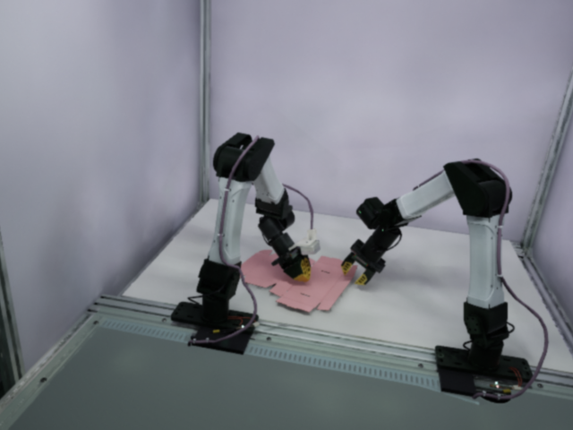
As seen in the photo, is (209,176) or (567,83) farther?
(209,176)

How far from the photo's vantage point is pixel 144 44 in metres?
1.30

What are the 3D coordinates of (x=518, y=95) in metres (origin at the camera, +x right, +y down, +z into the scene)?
(0.754, -0.388, 1.593)

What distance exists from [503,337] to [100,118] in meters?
1.02

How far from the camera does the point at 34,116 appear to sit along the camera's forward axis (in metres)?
0.91

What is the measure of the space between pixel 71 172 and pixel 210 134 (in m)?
0.83

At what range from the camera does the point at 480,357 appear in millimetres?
1048

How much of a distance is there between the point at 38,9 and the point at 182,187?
882 mm

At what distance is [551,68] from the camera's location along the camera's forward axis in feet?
5.07

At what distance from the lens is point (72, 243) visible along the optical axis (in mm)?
1089

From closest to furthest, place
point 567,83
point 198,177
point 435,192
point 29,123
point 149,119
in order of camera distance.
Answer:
point 29,123 < point 435,192 < point 149,119 < point 567,83 < point 198,177

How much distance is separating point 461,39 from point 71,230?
1282 mm

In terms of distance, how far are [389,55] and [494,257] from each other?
87.1cm

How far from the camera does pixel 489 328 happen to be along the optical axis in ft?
3.34

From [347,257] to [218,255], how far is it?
385 mm

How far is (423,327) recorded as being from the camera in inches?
48.09

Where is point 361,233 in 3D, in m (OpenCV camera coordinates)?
(0.259, 0.064, 1.702)

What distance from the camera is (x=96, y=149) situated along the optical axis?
1.13 m

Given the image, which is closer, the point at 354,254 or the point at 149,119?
the point at 354,254

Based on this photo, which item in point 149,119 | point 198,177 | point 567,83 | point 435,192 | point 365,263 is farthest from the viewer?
point 198,177

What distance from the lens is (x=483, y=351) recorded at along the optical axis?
40.94 inches

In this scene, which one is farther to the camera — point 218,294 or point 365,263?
point 365,263

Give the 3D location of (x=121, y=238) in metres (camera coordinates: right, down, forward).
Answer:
(-0.443, 0.064, 1.318)
